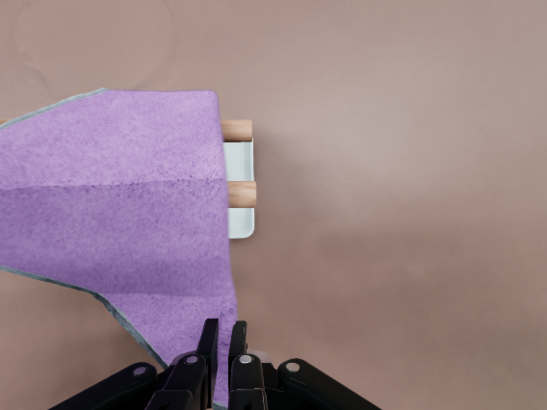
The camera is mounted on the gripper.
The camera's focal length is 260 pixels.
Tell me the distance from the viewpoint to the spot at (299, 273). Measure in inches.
Its depth is about 10.6 in.
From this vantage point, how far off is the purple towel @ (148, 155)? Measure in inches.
Looks like 4.5 in.
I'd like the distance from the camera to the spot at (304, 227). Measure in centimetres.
26.8 cm from the camera.
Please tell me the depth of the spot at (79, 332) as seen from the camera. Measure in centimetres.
Its depth is about 25.0 cm.
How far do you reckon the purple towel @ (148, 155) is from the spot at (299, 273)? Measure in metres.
Somewhere around 0.198 m.
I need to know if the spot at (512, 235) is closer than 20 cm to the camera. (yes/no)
No
